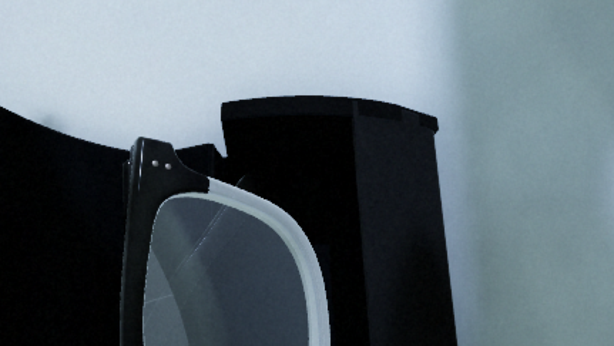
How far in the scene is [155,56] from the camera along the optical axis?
5.29 inches

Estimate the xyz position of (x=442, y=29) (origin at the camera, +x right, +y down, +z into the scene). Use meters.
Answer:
(0.036, -0.041, 0.151)

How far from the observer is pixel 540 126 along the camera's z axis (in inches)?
5.70

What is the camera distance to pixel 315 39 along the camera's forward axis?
144 mm

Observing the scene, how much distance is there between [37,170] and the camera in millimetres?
97

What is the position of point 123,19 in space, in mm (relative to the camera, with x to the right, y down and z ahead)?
(-58, -47, 136)

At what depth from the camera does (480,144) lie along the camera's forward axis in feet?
0.461

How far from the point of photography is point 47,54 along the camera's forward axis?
12.9 centimetres

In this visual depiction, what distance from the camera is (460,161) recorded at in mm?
138

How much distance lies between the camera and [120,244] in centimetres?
11.1

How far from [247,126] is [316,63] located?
0.143ft

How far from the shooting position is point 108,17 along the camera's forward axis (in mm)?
136

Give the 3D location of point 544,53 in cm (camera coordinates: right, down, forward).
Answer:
(6.3, -3.3, 15.3)
